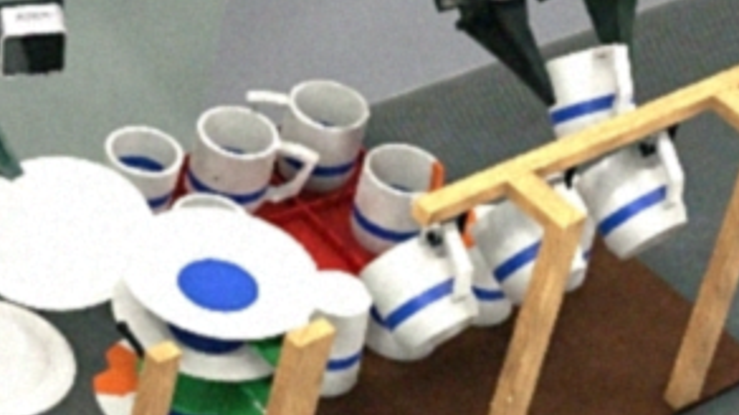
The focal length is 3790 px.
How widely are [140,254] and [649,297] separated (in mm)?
509

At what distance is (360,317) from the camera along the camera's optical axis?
242.7 centimetres

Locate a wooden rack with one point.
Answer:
[603,350]

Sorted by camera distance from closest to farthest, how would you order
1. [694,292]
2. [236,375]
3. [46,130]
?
[236,375] → [694,292] → [46,130]

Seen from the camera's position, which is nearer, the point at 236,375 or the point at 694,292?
the point at 236,375

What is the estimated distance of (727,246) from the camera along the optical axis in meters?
2.435

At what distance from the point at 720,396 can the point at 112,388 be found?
481mm

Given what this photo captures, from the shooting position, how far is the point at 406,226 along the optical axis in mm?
2569

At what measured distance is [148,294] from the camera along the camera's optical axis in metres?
2.189

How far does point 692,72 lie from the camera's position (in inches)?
112.10

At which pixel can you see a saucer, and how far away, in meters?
[87, 211], 2.309 meters

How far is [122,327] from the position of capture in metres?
2.154

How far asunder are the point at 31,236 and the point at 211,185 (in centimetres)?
28.9

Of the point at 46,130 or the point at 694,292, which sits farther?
the point at 46,130

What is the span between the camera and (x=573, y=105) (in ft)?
8.152

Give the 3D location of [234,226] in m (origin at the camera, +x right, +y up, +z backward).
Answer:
(-0.080, -0.011, -2.254)

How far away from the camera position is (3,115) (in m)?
4.038

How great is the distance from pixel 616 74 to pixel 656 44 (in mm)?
410

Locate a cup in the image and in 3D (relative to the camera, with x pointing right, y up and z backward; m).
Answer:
(423, 284), at (0.033, -0.047, -2.294)

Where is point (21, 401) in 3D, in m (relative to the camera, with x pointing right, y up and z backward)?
(-0.219, -0.122, -2.400)
